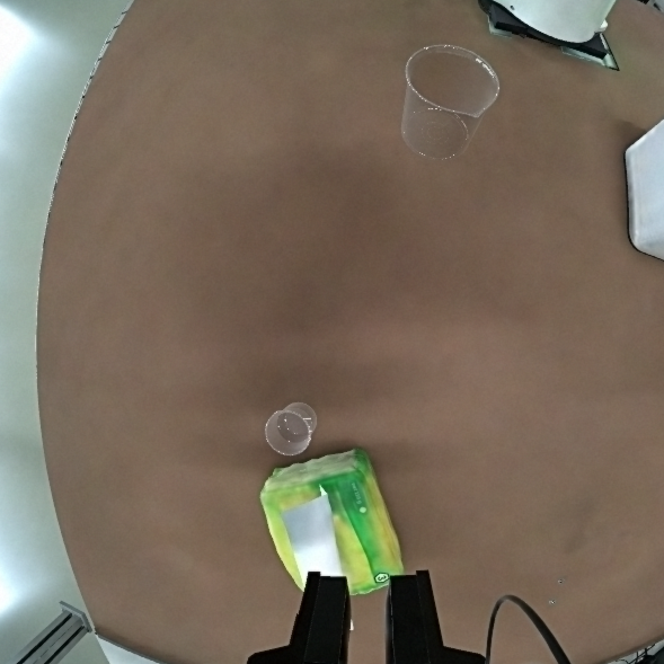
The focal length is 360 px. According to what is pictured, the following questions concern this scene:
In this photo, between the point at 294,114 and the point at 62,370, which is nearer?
the point at 294,114

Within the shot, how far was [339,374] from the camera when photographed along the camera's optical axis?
0.328 meters

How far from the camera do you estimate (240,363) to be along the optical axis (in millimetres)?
338

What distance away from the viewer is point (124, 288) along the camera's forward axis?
13.95 inches

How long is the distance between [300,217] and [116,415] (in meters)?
0.299

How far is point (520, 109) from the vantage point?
307mm

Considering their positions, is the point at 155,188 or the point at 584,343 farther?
the point at 155,188

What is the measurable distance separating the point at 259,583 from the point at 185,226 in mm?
403

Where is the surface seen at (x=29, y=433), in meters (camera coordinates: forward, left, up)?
(1.219, 1.426, -0.451)

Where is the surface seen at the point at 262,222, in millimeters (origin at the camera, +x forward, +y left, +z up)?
(337, 69, 107)

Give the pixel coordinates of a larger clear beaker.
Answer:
[439,133]

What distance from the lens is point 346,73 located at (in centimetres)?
32.8

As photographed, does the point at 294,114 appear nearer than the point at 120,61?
Yes

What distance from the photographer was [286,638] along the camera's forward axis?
0.335 m

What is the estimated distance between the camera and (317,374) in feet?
1.082

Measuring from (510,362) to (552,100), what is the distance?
315mm

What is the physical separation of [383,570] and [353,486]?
9.0 cm

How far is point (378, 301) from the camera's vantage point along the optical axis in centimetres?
32.4
